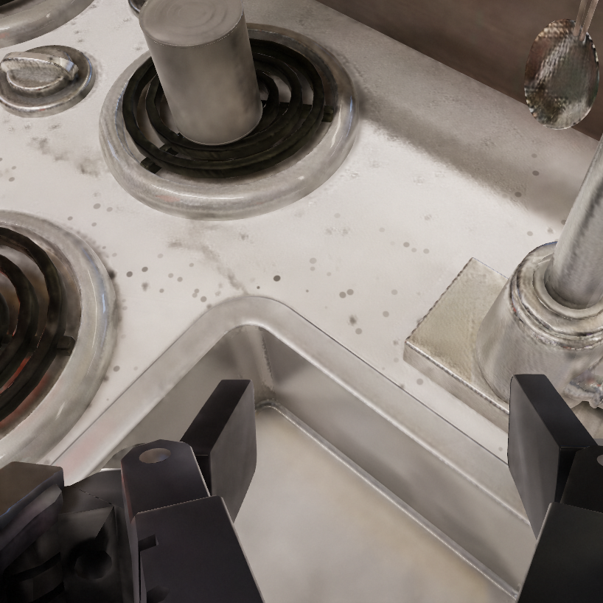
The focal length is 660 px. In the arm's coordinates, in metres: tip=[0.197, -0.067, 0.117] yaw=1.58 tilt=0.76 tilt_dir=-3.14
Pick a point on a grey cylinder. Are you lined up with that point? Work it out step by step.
Grey cylinder: at (197, 85)
Where the gripper would land, going straight down: (377, 544)
Error right in the picture ~ -0.079 m
Error up in the picture ~ 0.161 m
Picture right, in the arm's axes = (cos(yaw), sin(yaw)) = (cos(1.58), sin(1.58)) = (-0.009, 1.000)
Picture up, in the arm's axes = (-sin(yaw), cos(yaw)) = (-1.000, -0.009)
Move = error right * picture right + error up * picture up = -0.079 * (-0.009, 1.000) + 0.161 * (-1.000, -0.009) = (-0.160, -0.080) m
New position = tip + move = (0.197, -0.067) + (-0.160, -0.080) = (0.037, -0.147) m
Length of the move = sqrt((-0.160)**2 + (-0.080)**2) = 0.179 m
Lined up (within 0.02 m)? 0.179 >= 0.02, so no
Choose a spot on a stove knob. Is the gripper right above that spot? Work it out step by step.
Stove knob: at (31, 78)
Where the gripper would land, going straight down: (377, 544)
Error right in the picture ~ -0.186 m
Error up in the picture ~ 0.215 m
Picture right, in the arm's axes = (cos(yaw), sin(yaw)) = (cos(1.58), sin(1.58)) = (-0.009, 1.000)
Picture up, in the arm's axes = (-sin(yaw), cos(yaw)) = (-1.000, -0.009)
Move = error right * picture right + error up * picture up = -0.186 * (-0.009, 1.000) + 0.215 * (-1.000, -0.009) = (-0.213, -0.188) m
New position = tip + move = (0.197, -0.067) + (-0.213, -0.188) = (-0.016, -0.255) m
Length of the move = sqrt((-0.213)**2 + (-0.188)**2) = 0.284 m
Lined up (within 0.02 m)? 0.284 >= 0.02, so no
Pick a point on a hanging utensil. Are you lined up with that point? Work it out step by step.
Hanging utensil: at (549, 79)
Where the gripper would land, going straight down: (377, 544)
Error right in the picture ~ 0.067 m
Error up in the picture ~ 0.145 m
Picture right, in the arm's axes = (cos(yaw), sin(yaw)) = (cos(1.58), sin(1.58)) = (-0.009, 1.000)
Picture up, in the arm's axes = (-sin(yaw), cos(yaw)) = (-1.000, -0.009)
Move = error right * picture right + error up * picture up = 0.067 * (-0.009, 1.000) + 0.145 * (-1.000, -0.009) = (-0.146, 0.066) m
New position = tip + move = (0.197, -0.067) + (-0.146, 0.066) = (0.051, -0.001) m
Length of the move = sqrt((-0.146)**2 + 0.066**2) = 0.160 m
Lined up (within 0.02 m)? 0.160 >= 0.02, so no
